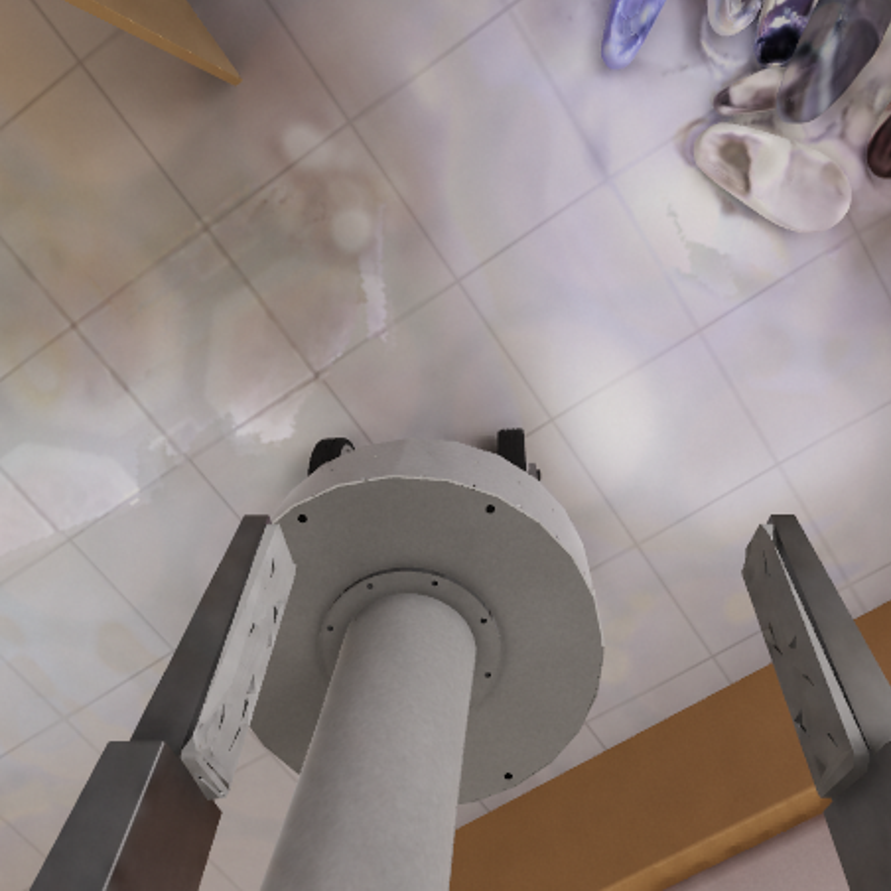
camera to the white shoe seen at x=779, y=180 distance pls
0.962 metres
The white shoe seen at x=779, y=180: how long?
0.270 metres
